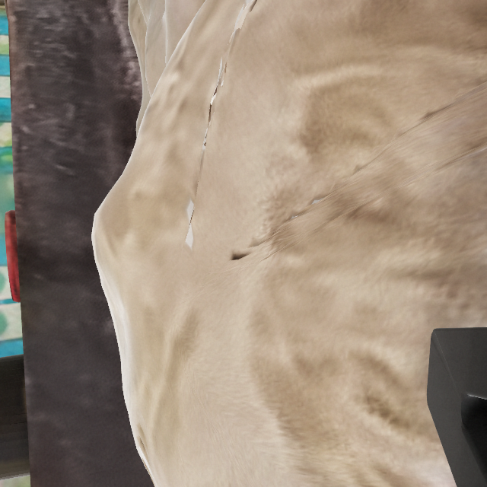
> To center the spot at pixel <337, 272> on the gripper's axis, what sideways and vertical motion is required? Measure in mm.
right 32, then up 13
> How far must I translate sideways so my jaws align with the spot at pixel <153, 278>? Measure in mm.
left 13
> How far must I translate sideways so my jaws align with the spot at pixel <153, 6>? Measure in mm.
left 42
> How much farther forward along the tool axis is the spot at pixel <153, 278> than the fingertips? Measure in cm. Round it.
5
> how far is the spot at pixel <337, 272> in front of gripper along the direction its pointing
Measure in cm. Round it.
2
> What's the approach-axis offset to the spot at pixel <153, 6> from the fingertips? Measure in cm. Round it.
25
